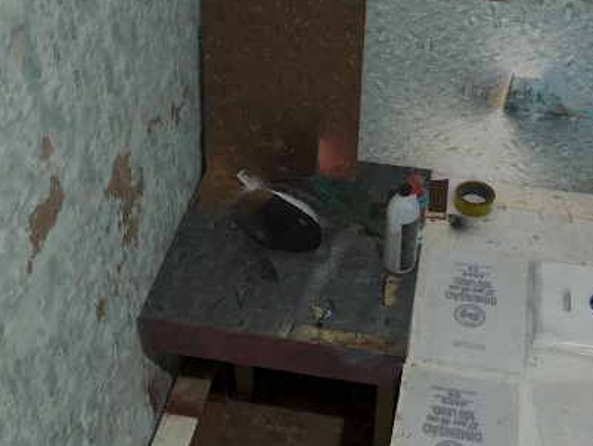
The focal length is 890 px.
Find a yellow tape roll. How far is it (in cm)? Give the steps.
Pixel: (474, 207)
Edges: (454, 198), (495, 198)
Apparent size = 495 - 454 = 41 px
Real size ~ 12.1 cm
Depth = focal length * real size / apparent size = 890 * 12.1 / 41 = 262.7 cm
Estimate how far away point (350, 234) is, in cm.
259.6
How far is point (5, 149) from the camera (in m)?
1.622
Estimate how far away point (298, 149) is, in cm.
273.6
